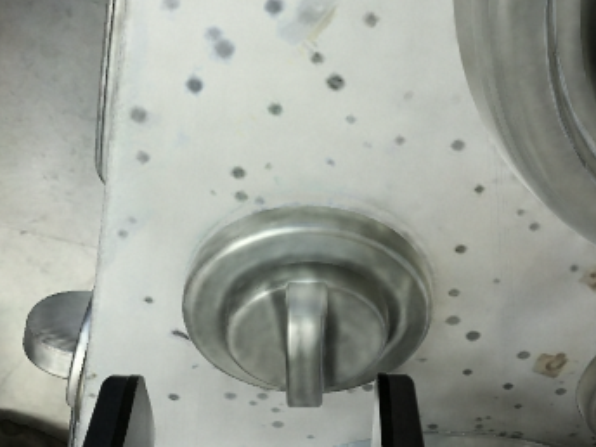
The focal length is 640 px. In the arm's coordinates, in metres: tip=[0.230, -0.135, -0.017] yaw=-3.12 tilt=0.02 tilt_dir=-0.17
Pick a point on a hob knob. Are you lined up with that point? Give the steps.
Hob knob: at (312, 319)
Going straight down, the gripper lands at: (267, 343)
Offset right in the image ~ 0.009 m
Offset up in the image ~ 0.014 m
Image right, in the arm's axes = (cos(yaw), sin(yaw)) = (cos(-3.12), sin(-3.12)) = (-1.000, -0.022)
Image up, in the arm's axes = (-sin(yaw), cos(yaw)) = (0.022, -1.000)
Move = offset right * image right + offset up * image up = 0.009 * (-1.000, -0.022) + 0.014 * (0.022, -1.000) = (-0.009, -0.014) m
New position = tip + move = (0.230, -0.135) + (-0.009, -0.014) = (0.221, -0.149) m
Distance to move = sqrt((-0.009)**2 + (-0.014)**2) = 0.017 m
Lined up (within 0.02 m)? 0.017 < 0.02, so yes
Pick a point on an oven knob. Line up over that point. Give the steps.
Oven knob: at (44, 333)
Going straight down, the gripper lands at: (267, 343)
Offset right in the image ~ -0.080 m
Offset up in the image ~ -0.060 m
Image right, in the arm's axes = (cos(yaw), sin(yaw)) = (cos(-3.12), sin(-3.12)) = (-1.000, -0.022)
Image up, in the arm's axes = (-sin(yaw), cos(yaw)) = (0.022, -1.000)
Move = offset right * image right + offset up * image up = -0.080 * (-1.000, -0.022) + (-0.060) * (0.022, -1.000) = (0.079, 0.062) m
New position = tip + move = (0.230, -0.135) + (0.079, 0.062) = (0.309, -0.073) m
Distance to move = sqrt(0.079**2 + 0.062**2) = 0.100 m
Lined up before moving (within 0.02 m)? 0.100 >= 0.02, so no
